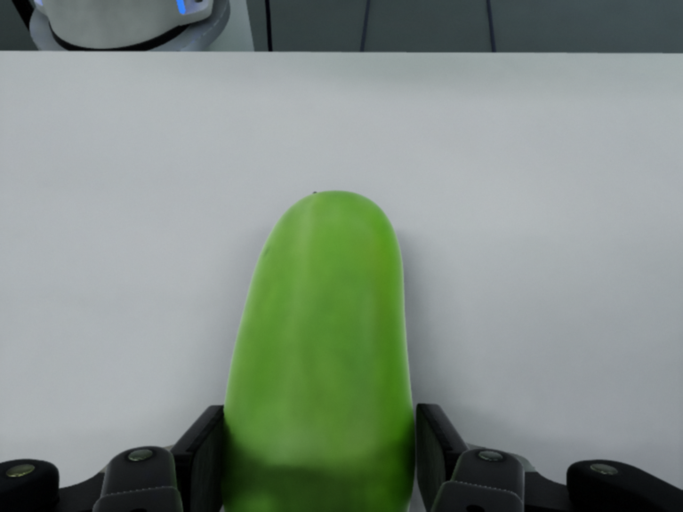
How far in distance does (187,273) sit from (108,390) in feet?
0.164

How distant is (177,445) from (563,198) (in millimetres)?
182

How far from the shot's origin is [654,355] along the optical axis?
0.175 metres

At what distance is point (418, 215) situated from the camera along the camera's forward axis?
0.211 metres

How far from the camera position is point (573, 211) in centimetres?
21.2

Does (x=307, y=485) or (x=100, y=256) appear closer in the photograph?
(x=307, y=485)

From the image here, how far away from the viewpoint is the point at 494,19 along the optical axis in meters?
1.645

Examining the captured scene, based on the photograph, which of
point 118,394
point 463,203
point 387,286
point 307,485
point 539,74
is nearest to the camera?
point 307,485

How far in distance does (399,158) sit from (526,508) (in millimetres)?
168

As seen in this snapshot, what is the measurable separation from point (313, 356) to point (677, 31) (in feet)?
6.478

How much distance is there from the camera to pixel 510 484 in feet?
0.269

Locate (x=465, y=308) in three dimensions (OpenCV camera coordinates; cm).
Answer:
(4.6, 1.9, 18.6)

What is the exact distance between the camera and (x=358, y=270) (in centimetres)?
14.0

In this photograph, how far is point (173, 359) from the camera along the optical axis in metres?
0.175

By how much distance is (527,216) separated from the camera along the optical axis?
210mm

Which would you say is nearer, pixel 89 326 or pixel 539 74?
pixel 89 326

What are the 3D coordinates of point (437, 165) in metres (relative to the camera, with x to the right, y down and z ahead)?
(0.044, -0.041, 0.227)
